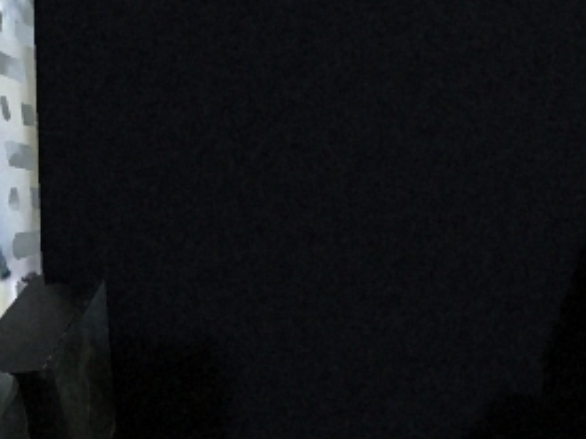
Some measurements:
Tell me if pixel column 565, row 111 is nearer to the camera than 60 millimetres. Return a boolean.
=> False
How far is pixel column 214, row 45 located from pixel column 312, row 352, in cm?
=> About 4.9 centimetres
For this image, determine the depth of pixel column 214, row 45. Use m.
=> About 0.101 metres
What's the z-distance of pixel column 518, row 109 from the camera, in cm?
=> About 9.9 centimetres
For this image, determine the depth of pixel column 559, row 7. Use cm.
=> About 9.9 centimetres
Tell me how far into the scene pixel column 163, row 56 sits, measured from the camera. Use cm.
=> About 10.1 centimetres
